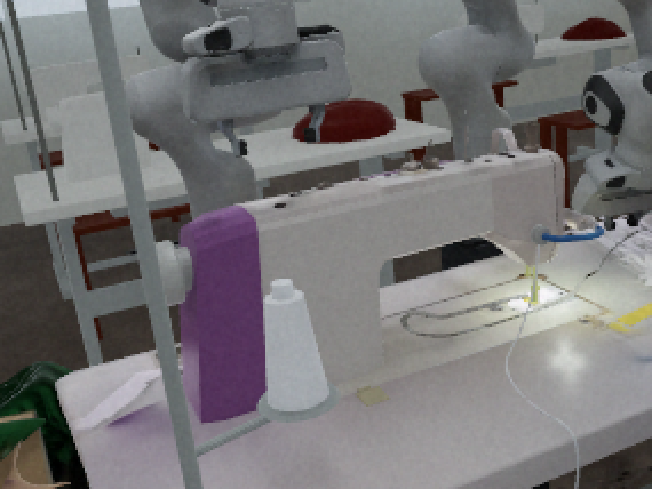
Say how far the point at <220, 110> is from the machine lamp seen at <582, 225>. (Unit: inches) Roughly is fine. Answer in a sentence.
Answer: The machine lamp seen at <582, 225> lies at a distance from the point at <220, 110> of about 21 inches.
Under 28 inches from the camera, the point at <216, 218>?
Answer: no
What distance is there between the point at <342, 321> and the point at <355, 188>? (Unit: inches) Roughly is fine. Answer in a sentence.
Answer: In the real scene, the point at <342, 321> and the point at <355, 188> are separated by 7 inches, point to point.
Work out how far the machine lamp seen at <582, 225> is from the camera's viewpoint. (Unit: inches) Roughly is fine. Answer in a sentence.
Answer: The depth at the machine lamp seen at <582, 225> is 43 inches.
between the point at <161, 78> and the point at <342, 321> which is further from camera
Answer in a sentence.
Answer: Between the point at <161, 78> and the point at <342, 321>, the one lying at greater depth is the point at <161, 78>.
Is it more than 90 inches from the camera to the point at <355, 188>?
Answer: no
